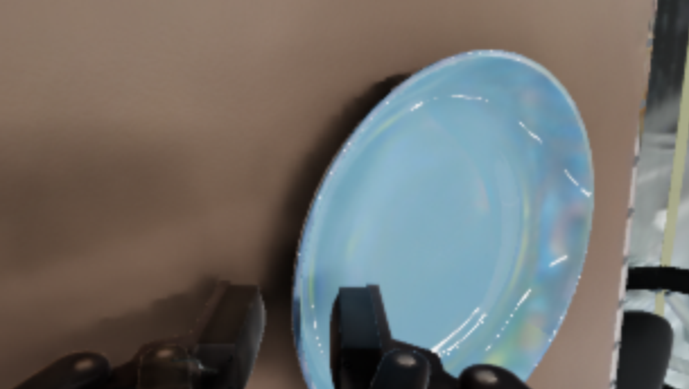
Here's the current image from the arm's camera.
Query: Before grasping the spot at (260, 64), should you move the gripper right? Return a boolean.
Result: false
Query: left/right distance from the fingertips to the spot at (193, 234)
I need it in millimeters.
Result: I'd say 41 millimeters to the left.
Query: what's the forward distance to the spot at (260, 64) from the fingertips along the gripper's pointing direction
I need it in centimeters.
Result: About 2.4 centimeters along the axis.
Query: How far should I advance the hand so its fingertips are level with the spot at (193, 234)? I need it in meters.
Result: Estimated 0.008 meters.
